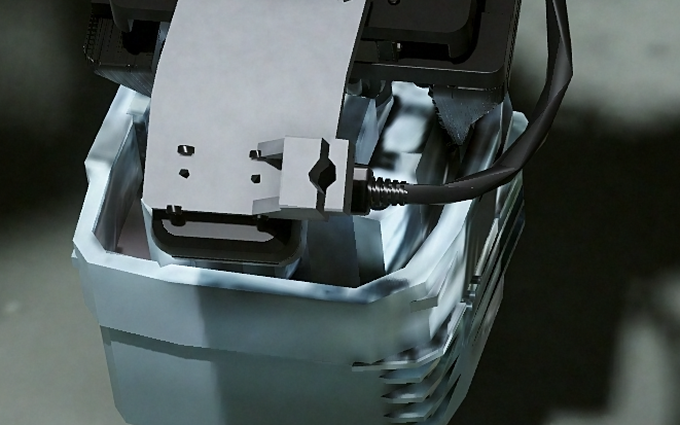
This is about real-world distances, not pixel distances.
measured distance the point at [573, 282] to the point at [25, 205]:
0.20 metres.
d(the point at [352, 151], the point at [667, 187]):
0.37 metres.
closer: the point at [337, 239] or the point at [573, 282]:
The point at [337, 239].
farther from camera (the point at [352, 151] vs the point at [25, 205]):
The point at [25, 205].
